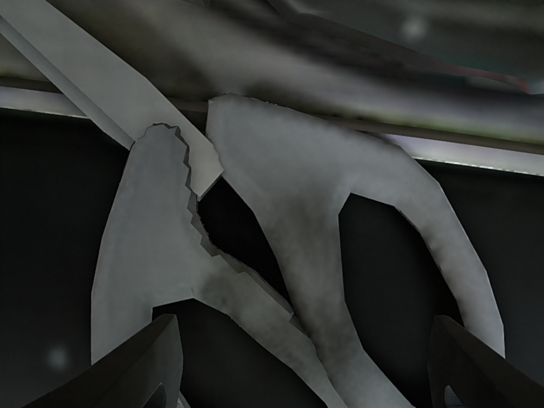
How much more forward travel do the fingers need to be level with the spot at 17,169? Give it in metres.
Around 0.044 m
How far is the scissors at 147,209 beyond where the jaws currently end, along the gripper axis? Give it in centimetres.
Around 2.1 cm
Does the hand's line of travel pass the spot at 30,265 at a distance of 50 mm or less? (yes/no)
No
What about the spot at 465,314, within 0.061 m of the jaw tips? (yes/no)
Yes
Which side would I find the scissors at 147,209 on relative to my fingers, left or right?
Left
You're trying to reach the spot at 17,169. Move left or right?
Left
